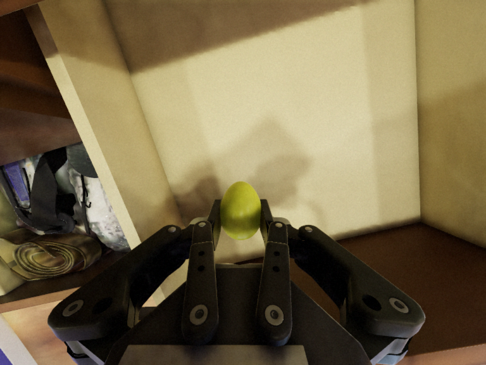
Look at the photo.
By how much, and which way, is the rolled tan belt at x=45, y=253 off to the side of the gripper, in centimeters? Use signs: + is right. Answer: -35.9
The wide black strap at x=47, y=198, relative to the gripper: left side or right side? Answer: left
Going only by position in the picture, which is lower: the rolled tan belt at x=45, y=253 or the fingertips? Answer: The rolled tan belt at x=45, y=253.
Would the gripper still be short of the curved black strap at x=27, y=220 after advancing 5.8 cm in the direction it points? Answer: Yes.
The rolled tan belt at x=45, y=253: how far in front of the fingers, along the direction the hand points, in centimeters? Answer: 9.0
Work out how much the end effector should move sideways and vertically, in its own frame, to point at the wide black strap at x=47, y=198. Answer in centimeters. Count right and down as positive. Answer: [-30.3, 3.3]
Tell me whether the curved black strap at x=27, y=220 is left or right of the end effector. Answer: left
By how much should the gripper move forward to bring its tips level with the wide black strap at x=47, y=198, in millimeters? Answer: 87
